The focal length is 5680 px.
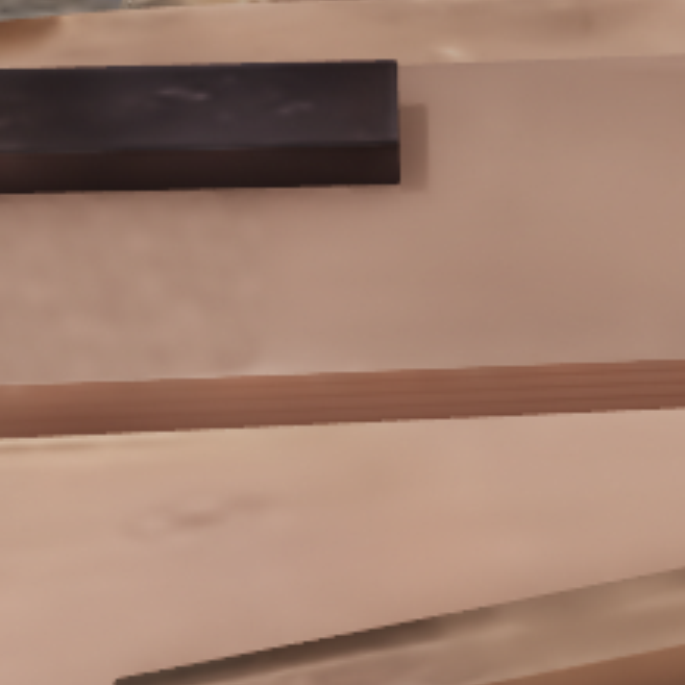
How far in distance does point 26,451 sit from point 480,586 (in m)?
0.107

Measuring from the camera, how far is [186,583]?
3.894ft

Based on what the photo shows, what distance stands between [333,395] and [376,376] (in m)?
0.011

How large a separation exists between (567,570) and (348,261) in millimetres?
120

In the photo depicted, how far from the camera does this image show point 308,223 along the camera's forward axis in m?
1.289

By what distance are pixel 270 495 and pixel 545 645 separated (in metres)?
0.084

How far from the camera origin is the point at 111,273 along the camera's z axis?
1276 millimetres

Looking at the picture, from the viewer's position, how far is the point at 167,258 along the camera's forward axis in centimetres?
128.0

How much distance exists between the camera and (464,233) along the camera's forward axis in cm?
128.4

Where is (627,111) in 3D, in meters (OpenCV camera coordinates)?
(0.066, -0.054, 1.320)

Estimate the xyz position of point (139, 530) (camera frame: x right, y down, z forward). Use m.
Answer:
(-0.043, 0.040, 1.200)

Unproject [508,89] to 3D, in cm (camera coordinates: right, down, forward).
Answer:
(3.9, -5.9, 132.8)

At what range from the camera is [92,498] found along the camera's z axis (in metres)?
1.208

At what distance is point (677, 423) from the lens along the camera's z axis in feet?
4.017

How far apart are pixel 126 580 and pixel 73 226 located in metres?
0.128

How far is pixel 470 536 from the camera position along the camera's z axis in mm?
1197

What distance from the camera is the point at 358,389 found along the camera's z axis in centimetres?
124.9
